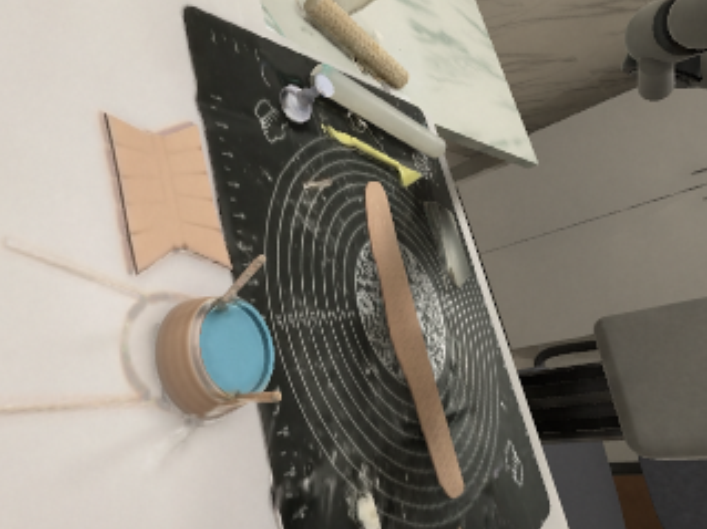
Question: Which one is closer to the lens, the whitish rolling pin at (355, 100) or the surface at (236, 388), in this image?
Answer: surface at (236, 388)

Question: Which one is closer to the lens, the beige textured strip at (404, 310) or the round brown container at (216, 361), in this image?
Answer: round brown container

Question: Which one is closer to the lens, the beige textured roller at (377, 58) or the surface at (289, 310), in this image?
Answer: surface at (289, 310)

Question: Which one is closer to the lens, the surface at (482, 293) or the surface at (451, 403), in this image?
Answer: surface at (451, 403)

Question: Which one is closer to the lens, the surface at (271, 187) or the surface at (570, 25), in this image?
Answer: surface at (271, 187)

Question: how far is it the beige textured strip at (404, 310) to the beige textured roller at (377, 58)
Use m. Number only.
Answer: 0.314

